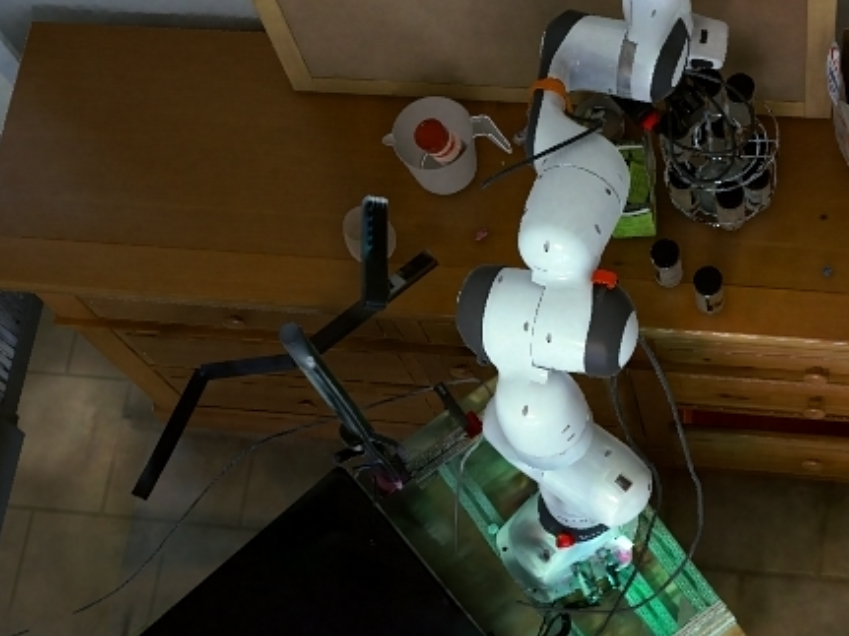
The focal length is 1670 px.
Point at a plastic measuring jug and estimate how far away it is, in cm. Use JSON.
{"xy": [440, 182], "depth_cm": 266.9}
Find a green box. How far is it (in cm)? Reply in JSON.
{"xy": [639, 219], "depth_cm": 260.1}
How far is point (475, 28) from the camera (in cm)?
259.8
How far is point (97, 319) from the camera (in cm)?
302.4
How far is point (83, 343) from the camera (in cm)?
370.0
